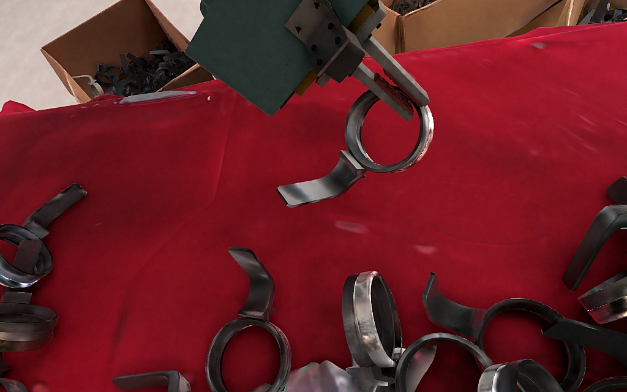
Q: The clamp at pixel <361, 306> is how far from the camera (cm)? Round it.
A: About 26cm.
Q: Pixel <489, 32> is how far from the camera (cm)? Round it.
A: About 110cm.
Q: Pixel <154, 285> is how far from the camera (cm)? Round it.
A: About 38cm.
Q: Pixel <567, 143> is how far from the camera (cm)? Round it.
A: About 36cm.
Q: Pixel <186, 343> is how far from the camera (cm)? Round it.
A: About 35cm.
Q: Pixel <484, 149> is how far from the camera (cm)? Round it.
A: About 37cm.
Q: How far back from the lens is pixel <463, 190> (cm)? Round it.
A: About 36cm.
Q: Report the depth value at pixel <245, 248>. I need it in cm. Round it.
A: About 28cm.
